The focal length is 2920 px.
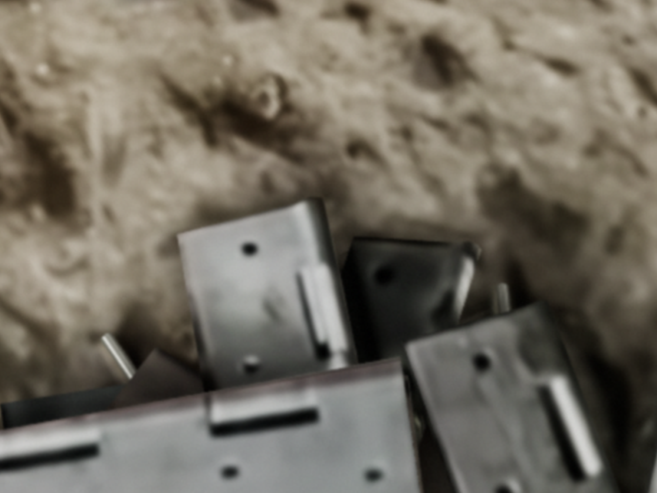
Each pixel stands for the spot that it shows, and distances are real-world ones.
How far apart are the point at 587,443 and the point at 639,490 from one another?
3.6 centimetres

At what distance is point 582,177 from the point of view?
0.775 meters

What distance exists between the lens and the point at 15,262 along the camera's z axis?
0.757 meters

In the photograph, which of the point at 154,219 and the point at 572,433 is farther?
the point at 154,219

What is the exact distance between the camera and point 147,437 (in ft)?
2.302

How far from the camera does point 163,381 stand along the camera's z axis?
0.731 m

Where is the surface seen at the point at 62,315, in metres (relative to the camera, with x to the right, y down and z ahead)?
(-0.068, 0.018, 0.752)

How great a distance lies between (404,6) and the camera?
794 mm

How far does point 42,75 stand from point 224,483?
0.470 feet

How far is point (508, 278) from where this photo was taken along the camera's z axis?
76.2cm

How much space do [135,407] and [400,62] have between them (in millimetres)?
137

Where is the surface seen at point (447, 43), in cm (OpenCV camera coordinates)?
(3.2, -5.5, 79.0)

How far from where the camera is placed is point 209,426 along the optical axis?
701 mm

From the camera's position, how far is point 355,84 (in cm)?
78.3

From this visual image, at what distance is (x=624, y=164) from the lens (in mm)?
777

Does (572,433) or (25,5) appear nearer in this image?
(572,433)

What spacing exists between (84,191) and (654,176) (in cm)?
15.1

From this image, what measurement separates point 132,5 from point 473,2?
0.092 meters

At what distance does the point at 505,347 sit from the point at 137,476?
0.097m

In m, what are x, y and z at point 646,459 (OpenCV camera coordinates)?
(0.081, 0.054, 0.743)
